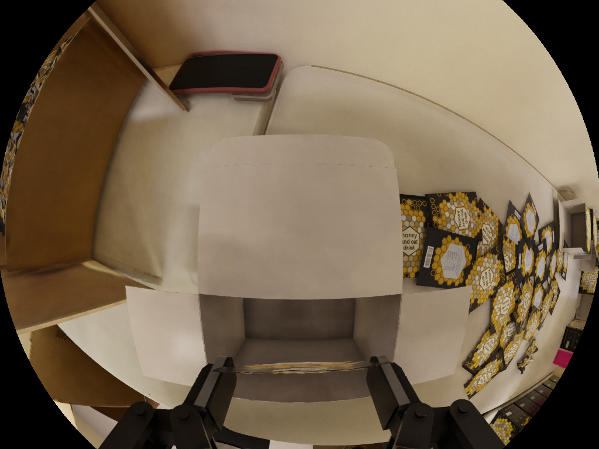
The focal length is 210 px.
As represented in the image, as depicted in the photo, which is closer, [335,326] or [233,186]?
[233,186]

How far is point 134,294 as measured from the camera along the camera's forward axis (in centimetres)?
11.1

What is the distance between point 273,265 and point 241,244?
23mm

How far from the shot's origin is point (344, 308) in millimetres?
227

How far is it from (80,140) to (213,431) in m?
0.364

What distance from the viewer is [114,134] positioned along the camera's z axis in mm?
231

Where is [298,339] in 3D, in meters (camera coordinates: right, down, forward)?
(-0.002, 0.137, 0.224)

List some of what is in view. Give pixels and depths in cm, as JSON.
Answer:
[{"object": "packet", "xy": [446, 265], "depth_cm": 22.3}]

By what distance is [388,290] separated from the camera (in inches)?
4.70

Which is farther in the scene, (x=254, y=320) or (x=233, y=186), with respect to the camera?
(x=254, y=320)

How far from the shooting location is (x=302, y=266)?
0.121 meters

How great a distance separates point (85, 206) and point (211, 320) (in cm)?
29.6

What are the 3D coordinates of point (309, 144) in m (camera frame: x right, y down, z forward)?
(0.006, -0.053, 0.132)

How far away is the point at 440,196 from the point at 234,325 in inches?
11.63

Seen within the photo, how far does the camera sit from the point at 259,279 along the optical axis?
4.73 inches

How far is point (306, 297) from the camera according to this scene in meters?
0.119

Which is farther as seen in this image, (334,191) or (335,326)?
(335,326)

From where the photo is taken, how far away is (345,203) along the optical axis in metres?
0.127
